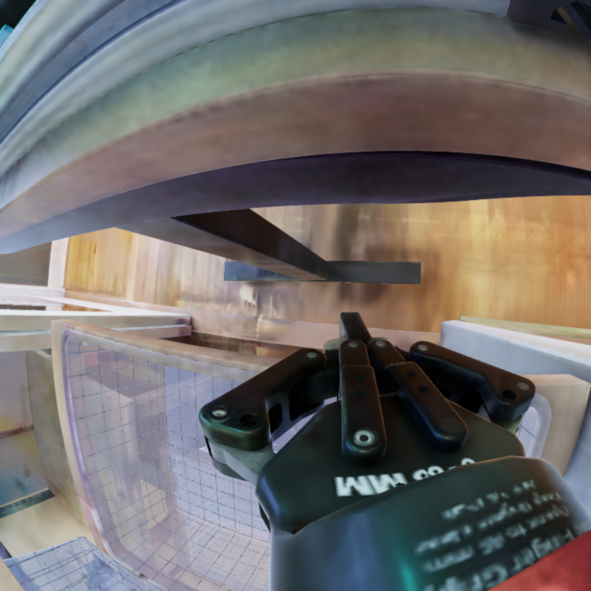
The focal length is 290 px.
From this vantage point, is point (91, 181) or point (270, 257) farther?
point (270, 257)

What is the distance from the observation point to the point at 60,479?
1.956ft

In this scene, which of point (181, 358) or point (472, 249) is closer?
point (181, 358)

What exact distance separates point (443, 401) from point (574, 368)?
0.695 ft

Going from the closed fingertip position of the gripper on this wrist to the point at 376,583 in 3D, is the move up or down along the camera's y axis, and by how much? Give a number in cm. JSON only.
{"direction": "down", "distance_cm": 2.0}

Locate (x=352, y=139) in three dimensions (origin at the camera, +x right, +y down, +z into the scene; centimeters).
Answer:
(1.4, -3.8, 6.5)

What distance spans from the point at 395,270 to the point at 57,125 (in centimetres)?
77.7

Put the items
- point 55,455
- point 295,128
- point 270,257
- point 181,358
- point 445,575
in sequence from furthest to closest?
point 55,455 → point 270,257 → point 181,358 → point 295,128 → point 445,575

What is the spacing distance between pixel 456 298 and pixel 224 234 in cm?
73.3

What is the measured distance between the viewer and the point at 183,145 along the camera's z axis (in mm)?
67

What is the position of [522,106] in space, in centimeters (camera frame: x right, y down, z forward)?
(4.6, -3.8, 3.8)

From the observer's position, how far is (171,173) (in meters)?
0.085

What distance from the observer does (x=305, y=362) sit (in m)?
0.114

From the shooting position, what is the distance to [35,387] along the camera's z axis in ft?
2.044

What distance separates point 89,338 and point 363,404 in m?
0.323

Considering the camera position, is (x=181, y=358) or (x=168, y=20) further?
(x=181, y=358)

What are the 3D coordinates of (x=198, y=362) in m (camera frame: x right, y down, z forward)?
(-0.080, 0.055, 0.229)

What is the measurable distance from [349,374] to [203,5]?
0.370 feet

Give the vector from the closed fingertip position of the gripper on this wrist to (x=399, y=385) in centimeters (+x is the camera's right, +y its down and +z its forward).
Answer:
(0.4, 1.2, -7.9)

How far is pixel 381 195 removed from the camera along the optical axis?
0.340ft

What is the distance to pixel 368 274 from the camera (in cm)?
78.3

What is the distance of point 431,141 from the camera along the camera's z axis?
0.198ft

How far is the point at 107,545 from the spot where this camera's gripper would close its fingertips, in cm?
56.0

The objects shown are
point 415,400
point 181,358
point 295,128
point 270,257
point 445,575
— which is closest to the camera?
point 445,575

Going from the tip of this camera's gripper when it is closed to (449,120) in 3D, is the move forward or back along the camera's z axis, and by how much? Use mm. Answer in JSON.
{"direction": "back", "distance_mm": 121}

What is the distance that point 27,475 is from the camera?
68.1 centimetres

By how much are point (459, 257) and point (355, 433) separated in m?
0.864
